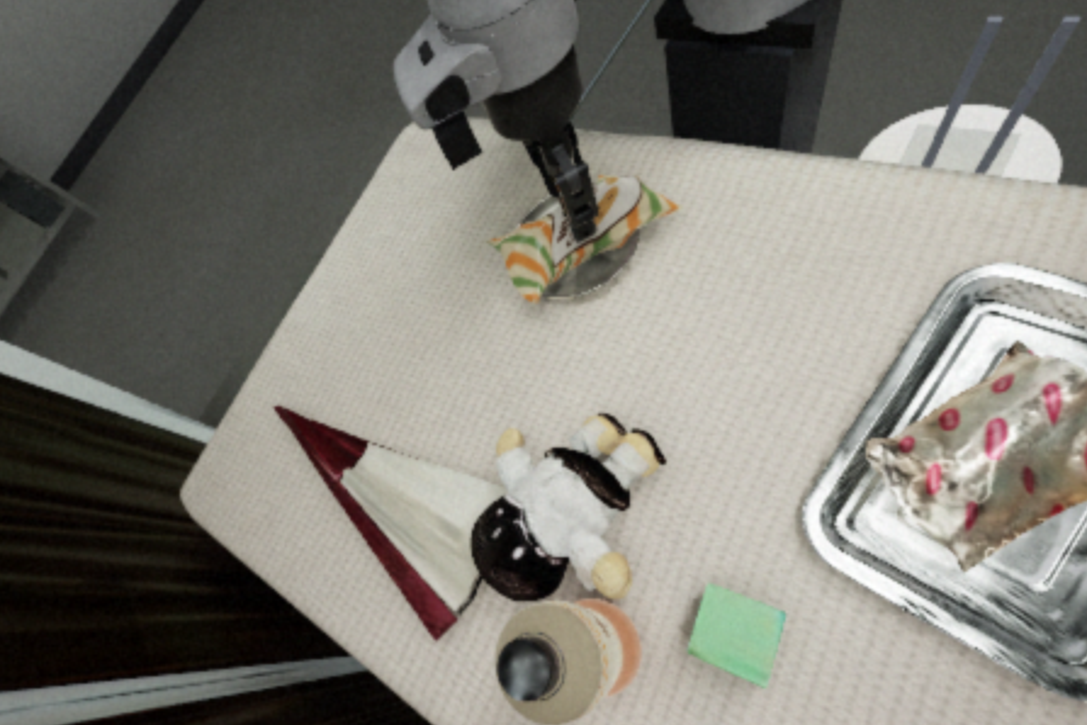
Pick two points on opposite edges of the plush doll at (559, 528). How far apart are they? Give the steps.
Physical size: about 15.6 cm
Edges: (539, 600), (591, 416)
Apparent size = sqrt((591 - 539)^2 + (600 - 416)^2) = 191 px
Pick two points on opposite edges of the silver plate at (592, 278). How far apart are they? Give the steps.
Physical size: about 9.5 cm
Edges: (552, 299), (636, 247)
Apparent size = sqrt((636 - 552)^2 + (299 - 247)^2) = 99 px
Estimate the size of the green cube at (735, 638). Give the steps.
Physical size: about 4.8 cm
Edges: (724, 668), (751, 598)
Apparent size = sqrt((751 - 724)^2 + (668 - 598)^2) = 75 px
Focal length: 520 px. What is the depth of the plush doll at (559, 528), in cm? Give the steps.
Depth = focal length * physical size / apparent size = 520 * 15.6 / 191 = 42.5 cm
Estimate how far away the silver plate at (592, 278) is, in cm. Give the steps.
Depth = focal length * physical size / apparent size = 520 * 9.5 / 99 = 49.9 cm
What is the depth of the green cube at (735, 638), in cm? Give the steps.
Depth = focal length * physical size / apparent size = 520 * 4.8 / 75 = 33.3 cm
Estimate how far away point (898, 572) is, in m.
0.360
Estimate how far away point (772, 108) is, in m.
0.603
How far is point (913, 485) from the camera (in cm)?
34.1
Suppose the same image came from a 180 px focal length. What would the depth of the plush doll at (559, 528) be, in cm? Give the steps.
Depth = focal length * physical size / apparent size = 180 * 15.6 / 191 = 14.7 cm
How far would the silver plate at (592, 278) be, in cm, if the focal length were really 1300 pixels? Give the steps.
Depth = focal length * physical size / apparent size = 1300 * 9.5 / 99 = 124.7 cm
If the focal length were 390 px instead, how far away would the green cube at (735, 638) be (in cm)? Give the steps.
Depth = focal length * physical size / apparent size = 390 * 4.8 / 75 = 25.0 cm
